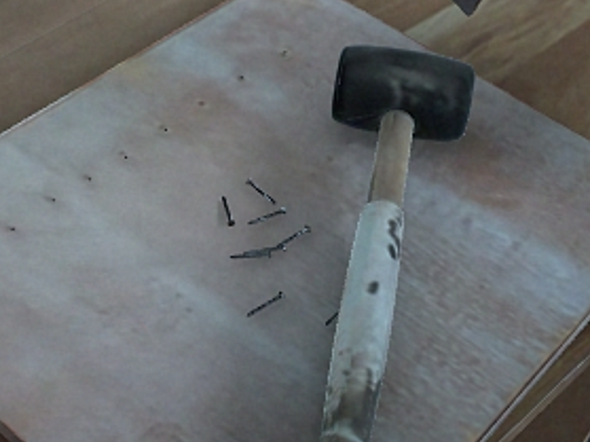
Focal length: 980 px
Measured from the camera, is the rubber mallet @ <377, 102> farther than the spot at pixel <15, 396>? Yes.
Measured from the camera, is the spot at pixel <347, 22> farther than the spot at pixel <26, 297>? Yes.
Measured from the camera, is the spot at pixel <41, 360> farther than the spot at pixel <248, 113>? No.
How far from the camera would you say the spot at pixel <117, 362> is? 48.8 centimeters.
